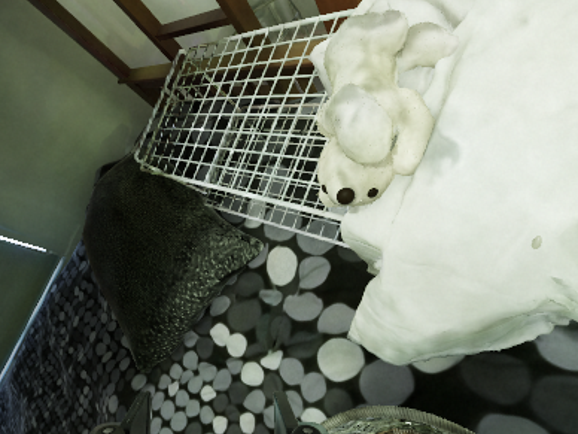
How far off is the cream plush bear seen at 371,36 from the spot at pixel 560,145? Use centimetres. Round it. 16 centimeters
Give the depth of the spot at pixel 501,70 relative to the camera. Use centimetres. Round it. 28 centimeters
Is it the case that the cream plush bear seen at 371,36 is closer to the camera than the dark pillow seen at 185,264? yes
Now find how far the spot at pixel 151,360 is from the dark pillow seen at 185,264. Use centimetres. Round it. 28 centimeters
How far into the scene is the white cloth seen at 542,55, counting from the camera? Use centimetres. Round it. 28 centimeters
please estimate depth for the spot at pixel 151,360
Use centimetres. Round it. 70 centimeters
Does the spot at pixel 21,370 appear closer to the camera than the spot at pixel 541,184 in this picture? no
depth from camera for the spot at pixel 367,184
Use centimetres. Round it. 28 centimeters
